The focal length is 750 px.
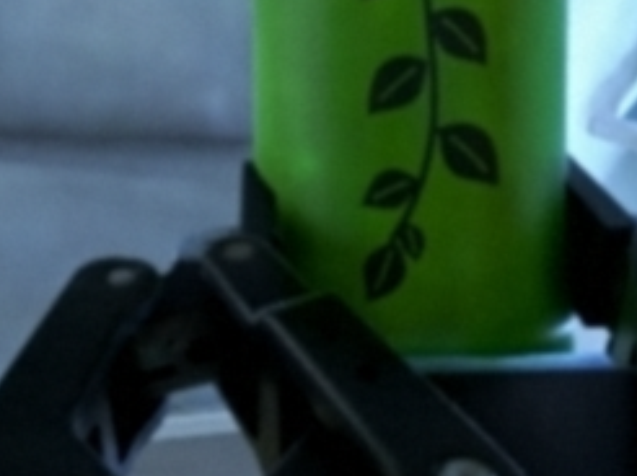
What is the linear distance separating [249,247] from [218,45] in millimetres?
226

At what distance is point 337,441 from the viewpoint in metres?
0.09

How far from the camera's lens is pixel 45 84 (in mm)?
320

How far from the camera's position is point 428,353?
13.1 cm

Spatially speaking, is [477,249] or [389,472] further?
[477,249]

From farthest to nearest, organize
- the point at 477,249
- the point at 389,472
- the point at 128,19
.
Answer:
the point at 128,19 → the point at 477,249 → the point at 389,472

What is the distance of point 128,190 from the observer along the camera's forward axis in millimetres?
301

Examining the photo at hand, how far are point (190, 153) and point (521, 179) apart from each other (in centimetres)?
22.9

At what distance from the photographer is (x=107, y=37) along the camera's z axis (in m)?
0.32

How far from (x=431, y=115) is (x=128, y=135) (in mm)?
240

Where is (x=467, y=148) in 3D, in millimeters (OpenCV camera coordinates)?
(25, -15, 130)

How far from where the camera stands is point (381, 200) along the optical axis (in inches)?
5.14

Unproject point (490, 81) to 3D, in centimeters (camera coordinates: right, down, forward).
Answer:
(2.9, -2.7, 13.0)

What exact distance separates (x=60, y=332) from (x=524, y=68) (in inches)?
3.48

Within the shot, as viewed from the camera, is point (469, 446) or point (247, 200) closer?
point (469, 446)

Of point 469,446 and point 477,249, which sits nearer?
point 469,446

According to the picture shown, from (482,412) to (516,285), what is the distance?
0.04m

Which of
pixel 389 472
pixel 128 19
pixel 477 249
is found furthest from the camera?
pixel 128 19

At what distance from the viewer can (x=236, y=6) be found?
32.3cm

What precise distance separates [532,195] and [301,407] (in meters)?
0.06

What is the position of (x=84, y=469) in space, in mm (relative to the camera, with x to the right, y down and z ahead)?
(-26, 25, 81)

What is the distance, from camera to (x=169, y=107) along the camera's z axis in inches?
13.36

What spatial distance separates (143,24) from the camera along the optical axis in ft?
1.04
